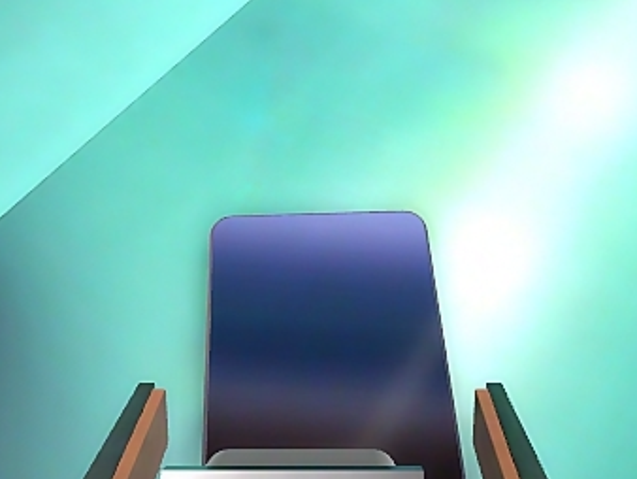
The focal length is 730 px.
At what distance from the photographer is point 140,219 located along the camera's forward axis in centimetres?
27.5

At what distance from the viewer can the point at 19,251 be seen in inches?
10.53

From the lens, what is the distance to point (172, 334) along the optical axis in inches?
10.12

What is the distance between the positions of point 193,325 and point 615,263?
0.157 meters

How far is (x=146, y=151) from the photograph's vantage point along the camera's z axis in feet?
0.946

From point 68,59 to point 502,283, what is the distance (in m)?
1.138

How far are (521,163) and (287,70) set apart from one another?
10.6 centimetres

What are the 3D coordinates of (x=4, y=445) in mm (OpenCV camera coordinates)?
(-96, 61, 240)

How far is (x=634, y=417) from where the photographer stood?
0.828 ft

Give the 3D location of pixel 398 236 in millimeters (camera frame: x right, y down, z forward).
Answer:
(29, -2, 268)

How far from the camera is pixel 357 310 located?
25.5cm

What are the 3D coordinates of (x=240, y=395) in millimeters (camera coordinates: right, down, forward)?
(-24, 47, 241)

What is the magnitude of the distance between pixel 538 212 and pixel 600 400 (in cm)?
7.2

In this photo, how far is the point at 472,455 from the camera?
0.245 m

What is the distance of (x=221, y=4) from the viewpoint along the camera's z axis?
1314 millimetres

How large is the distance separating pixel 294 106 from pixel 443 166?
6.7cm

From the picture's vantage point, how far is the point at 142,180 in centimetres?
28.3

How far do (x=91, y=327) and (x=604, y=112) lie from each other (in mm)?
223
